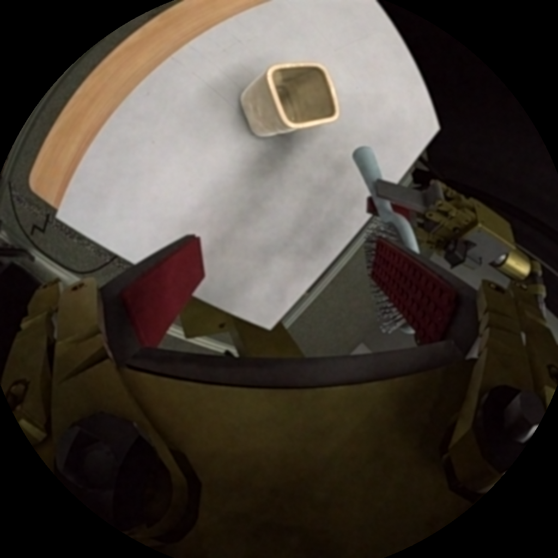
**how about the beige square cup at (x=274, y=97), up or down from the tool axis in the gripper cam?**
up

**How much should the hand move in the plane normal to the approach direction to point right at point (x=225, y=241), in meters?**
left: 0.092 m, down: 0.053 m

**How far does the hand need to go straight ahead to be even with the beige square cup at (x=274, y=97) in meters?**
around 0.105 m

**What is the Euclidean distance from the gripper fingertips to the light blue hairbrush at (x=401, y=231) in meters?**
around 0.115 m

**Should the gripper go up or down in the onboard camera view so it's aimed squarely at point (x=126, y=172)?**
up

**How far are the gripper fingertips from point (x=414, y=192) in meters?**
around 0.177 m

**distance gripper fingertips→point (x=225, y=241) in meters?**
around 0.237 m

